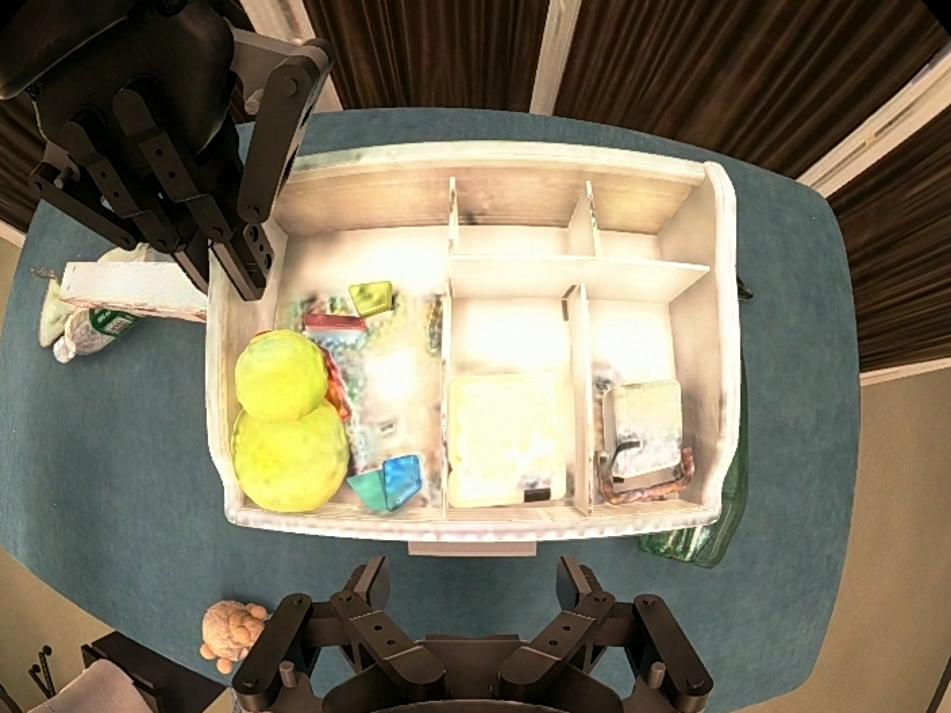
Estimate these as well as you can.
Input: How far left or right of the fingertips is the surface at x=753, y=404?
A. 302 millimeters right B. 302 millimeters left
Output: A
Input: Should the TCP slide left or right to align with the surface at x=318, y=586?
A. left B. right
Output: A
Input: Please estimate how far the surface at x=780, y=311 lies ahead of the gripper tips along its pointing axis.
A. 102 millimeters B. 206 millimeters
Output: B
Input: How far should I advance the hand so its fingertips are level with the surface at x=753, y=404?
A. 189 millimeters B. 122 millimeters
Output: A
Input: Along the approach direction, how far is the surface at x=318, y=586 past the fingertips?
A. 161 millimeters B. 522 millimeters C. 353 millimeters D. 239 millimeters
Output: A
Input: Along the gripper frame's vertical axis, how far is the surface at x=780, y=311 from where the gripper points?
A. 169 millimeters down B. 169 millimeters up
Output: B
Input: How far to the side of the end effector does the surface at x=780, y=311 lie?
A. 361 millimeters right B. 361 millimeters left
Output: A
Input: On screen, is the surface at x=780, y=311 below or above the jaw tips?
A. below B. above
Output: B
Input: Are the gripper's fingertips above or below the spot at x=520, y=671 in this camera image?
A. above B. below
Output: A
